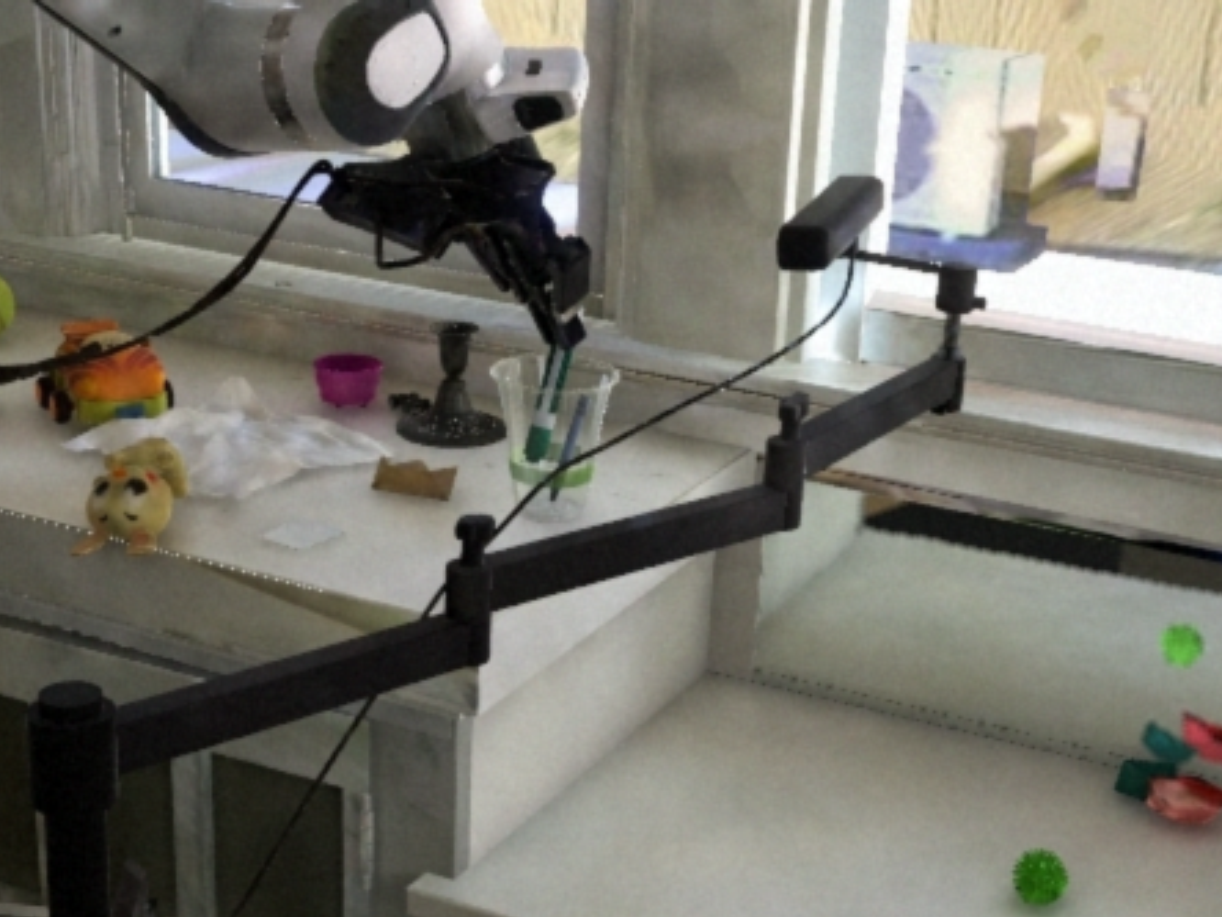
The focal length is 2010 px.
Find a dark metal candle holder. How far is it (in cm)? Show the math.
Location: (458, 403)
Edge pixels: (451, 322), (451, 448)
Span in pixels = 448 - 322 = 126 px
True span ≈ 10.7 cm
Distance = focal length · true span / span in pixels = 2010 · 10.7 / 126 = 170.7 cm
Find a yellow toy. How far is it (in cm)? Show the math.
Location: (111, 510)
Edge pixels: (94, 487), (168, 517)
Span in pixels = √((168 - 94)² + (517 - 487)²) = 80 px
True span ≈ 5.4 cm
Distance = focal length · true span / span in pixels = 2010 · 5.4 / 80 = 135.7 cm
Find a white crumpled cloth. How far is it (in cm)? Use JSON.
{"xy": [235, 458], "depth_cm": 156.9}
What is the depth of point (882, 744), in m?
1.653
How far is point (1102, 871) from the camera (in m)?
1.472
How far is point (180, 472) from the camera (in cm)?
145.1
